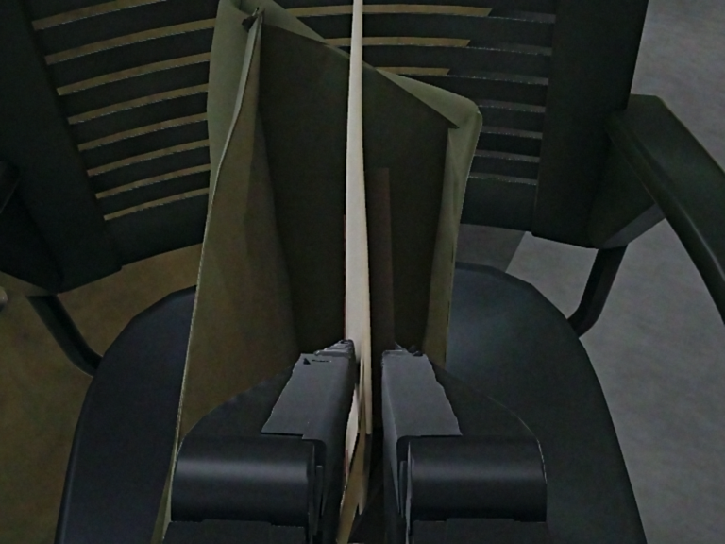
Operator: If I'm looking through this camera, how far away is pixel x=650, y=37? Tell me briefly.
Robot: About 1881 mm.
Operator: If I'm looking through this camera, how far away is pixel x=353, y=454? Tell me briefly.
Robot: About 150 mm.
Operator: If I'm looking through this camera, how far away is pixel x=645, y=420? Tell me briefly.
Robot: About 1253 mm.
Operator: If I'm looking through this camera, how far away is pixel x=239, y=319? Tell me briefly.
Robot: About 278 mm.
